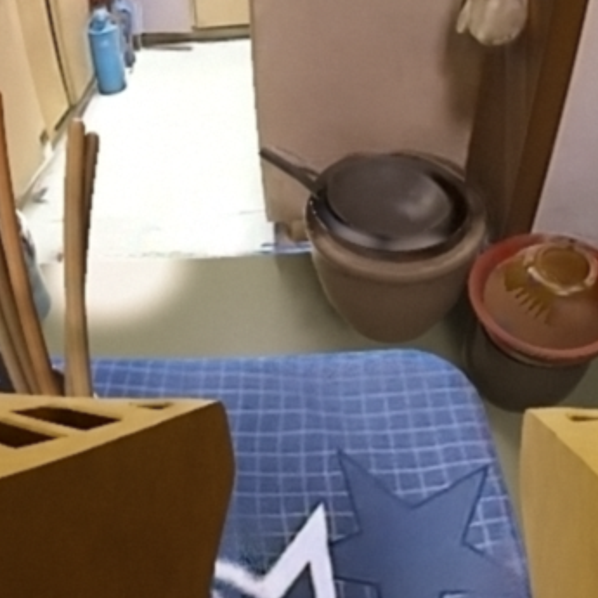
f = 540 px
Need depth of the point at 134,472 from the camera. -> about 53 mm
Taking depth into account, what's the distance between the point at 125,546 and the point at 134,472? -> about 8 mm
Taking 400 mm as the threshold, is the point at 7,378 beyond it from the camera? Yes or no? -> no
Give an estimate of the distance between the point at 141,493 and the point at 7,378. -> about 193 mm
